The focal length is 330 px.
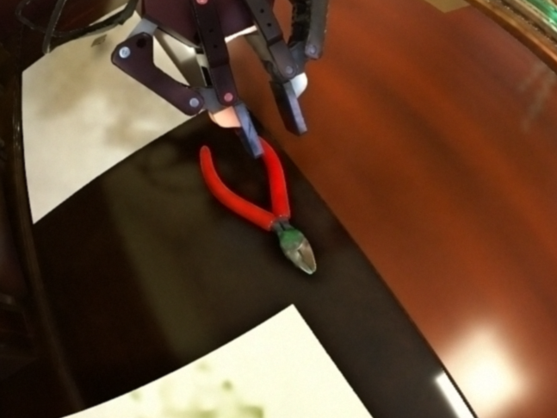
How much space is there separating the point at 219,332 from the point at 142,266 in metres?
0.071

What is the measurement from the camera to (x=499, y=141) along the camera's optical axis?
22.4 cm

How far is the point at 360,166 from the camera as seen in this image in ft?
0.733

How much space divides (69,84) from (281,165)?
27.6 centimetres

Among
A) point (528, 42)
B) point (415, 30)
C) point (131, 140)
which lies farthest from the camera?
point (528, 42)

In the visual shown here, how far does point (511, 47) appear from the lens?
10.73 inches

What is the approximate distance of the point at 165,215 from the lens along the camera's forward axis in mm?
222

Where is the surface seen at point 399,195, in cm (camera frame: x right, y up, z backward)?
(8.2, 1.0, -21.2)

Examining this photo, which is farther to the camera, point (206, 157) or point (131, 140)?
point (131, 140)

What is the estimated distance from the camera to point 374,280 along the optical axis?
7.58 inches

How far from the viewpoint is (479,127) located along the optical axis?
231mm

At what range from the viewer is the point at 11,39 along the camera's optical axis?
0.393 metres

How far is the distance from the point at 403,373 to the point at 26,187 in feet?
1.148

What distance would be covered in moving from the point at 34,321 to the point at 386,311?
0.253 metres

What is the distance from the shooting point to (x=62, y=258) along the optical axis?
21.6cm

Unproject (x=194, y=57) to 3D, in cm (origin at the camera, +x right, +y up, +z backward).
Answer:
(-8.1, 15.0, -29.1)

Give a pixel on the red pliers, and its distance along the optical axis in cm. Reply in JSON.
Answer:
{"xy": [293, 241], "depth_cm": 19.8}

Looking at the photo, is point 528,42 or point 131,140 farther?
point 528,42
